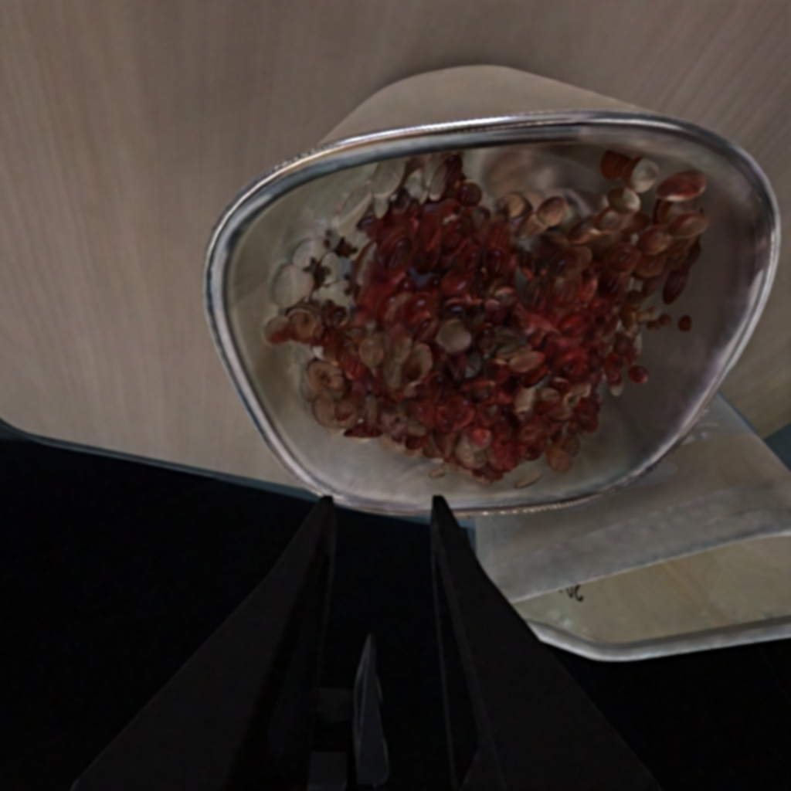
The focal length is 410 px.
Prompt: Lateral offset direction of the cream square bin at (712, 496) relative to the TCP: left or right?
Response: right

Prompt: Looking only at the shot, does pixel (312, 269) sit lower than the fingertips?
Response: no

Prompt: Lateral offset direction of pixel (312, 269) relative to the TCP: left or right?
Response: left

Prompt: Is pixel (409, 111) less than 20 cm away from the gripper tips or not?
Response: yes

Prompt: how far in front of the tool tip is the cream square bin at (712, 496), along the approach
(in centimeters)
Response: about 2.5 cm

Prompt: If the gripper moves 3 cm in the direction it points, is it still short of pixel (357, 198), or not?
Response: yes

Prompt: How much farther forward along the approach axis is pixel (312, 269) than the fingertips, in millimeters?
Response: about 56 mm

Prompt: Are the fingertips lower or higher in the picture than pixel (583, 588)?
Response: higher

